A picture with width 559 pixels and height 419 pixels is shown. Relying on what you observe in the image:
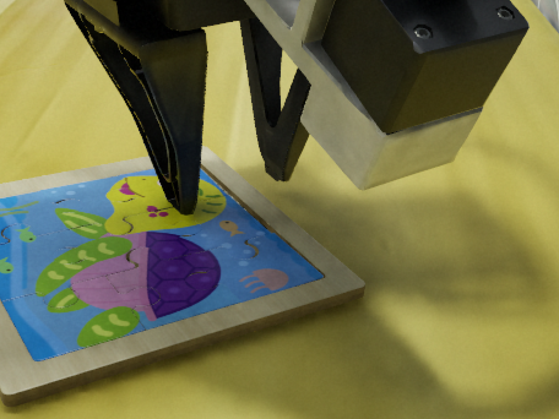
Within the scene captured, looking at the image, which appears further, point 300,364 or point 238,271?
point 238,271

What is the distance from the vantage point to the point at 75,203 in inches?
11.45

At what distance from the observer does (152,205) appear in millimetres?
293

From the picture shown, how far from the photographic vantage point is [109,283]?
0.822 ft

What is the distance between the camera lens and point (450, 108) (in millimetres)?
186

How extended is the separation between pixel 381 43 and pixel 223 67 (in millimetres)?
263

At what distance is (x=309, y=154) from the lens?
346mm

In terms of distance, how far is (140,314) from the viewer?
0.781 feet

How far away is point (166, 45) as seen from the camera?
0.752ft

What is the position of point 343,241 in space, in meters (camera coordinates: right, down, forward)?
(0.022, 0.011, 0.288)

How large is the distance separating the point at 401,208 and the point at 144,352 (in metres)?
0.123

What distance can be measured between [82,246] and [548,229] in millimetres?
160

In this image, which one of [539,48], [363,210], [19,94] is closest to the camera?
[363,210]

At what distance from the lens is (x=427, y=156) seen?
0.200 meters

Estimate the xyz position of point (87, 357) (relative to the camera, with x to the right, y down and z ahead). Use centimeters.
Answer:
(-4.9, 3.8, 22.1)

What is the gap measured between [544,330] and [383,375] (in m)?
0.055

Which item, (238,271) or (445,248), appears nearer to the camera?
(238,271)
